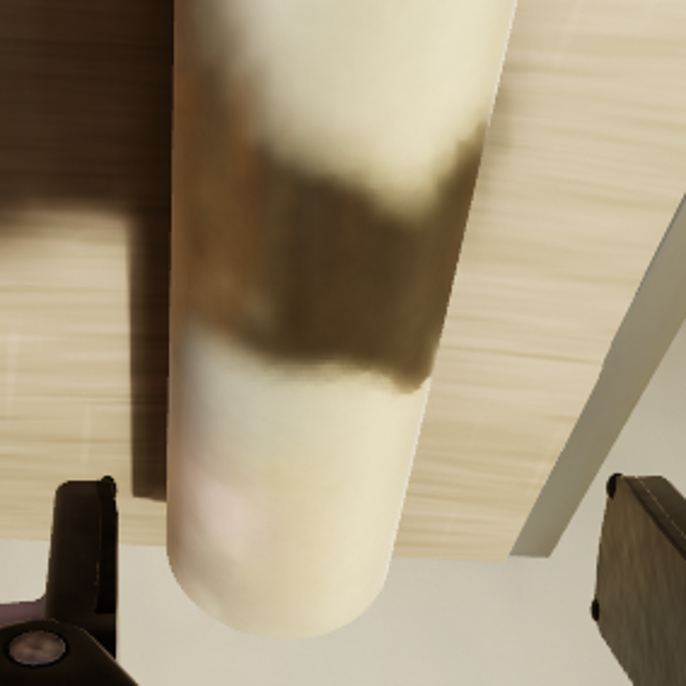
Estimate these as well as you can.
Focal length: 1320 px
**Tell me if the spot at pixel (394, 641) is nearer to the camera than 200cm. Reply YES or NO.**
YES.

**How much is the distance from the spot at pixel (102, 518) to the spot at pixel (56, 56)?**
Around 9cm.

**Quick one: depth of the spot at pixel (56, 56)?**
Around 20cm.

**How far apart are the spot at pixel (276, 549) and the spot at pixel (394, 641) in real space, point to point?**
Around 89cm.

